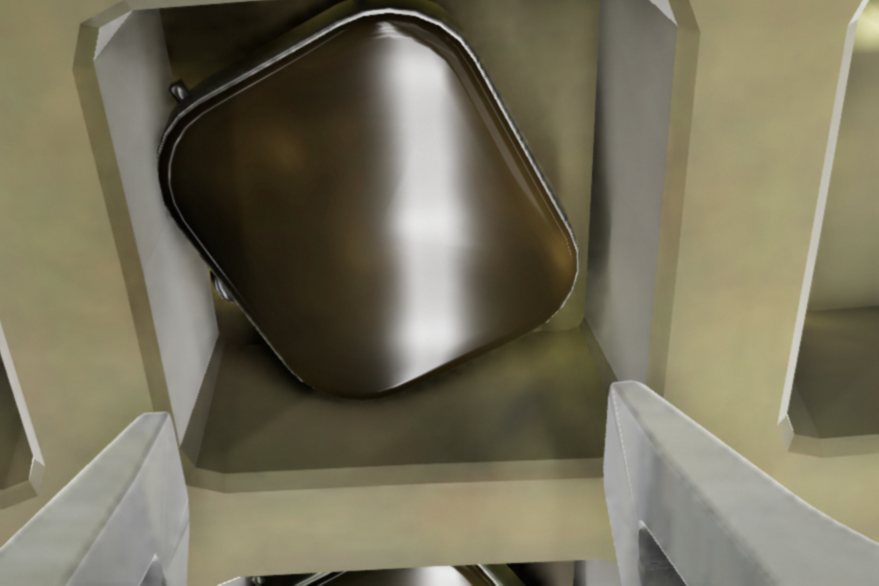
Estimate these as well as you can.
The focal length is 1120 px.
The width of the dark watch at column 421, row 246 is 0.04 meters.
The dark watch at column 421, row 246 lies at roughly 0.13 meters from the camera.
